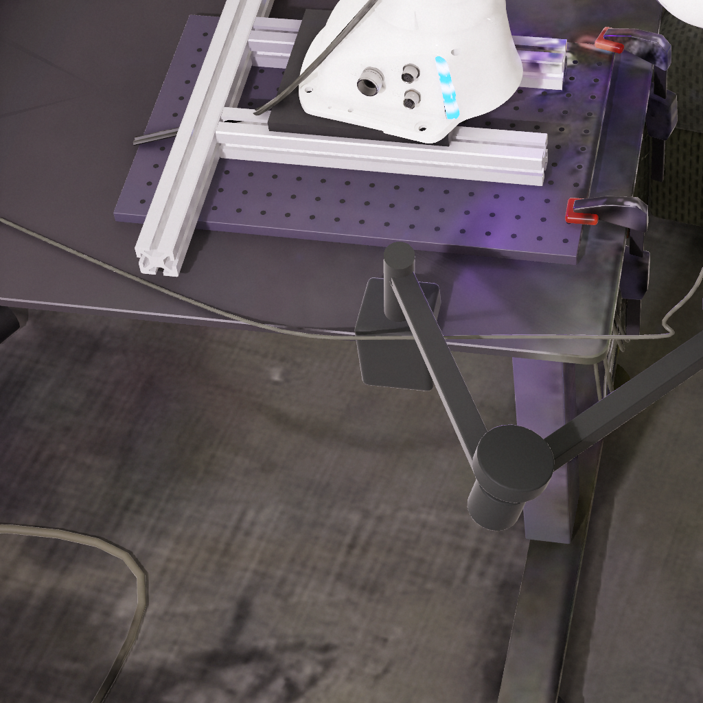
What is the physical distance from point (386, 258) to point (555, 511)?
2.561 feet

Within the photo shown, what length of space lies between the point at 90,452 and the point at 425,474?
474mm

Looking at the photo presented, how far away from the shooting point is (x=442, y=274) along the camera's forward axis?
1909 mm

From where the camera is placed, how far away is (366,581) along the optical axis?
2.587m

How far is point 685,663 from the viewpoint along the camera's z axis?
2460mm

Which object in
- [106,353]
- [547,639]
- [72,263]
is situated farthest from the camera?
[106,353]

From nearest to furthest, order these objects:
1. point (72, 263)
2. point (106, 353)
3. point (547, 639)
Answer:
point (72, 263) → point (547, 639) → point (106, 353)

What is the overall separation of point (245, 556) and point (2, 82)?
783mm

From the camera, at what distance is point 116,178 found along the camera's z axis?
2.034 m

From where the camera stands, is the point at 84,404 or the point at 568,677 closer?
the point at 568,677

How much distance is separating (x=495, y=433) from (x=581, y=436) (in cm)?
8.3

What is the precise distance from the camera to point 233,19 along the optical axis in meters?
2.100

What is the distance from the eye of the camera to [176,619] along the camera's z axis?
2580mm

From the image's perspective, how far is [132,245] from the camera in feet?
6.467

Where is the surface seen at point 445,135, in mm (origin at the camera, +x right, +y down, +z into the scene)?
(92, -211, 1936)

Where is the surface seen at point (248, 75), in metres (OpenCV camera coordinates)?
(-0.109, -0.292, 2.093)

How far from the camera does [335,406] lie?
2.780 metres

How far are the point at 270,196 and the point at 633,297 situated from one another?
378 mm

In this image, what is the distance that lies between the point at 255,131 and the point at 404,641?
81.5 centimetres

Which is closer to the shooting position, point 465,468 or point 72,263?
point 72,263

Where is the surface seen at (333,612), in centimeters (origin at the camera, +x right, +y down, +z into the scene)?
(-2.4, 33.8, 256.2)

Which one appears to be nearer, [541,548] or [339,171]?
[339,171]

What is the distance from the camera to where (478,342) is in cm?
185.2
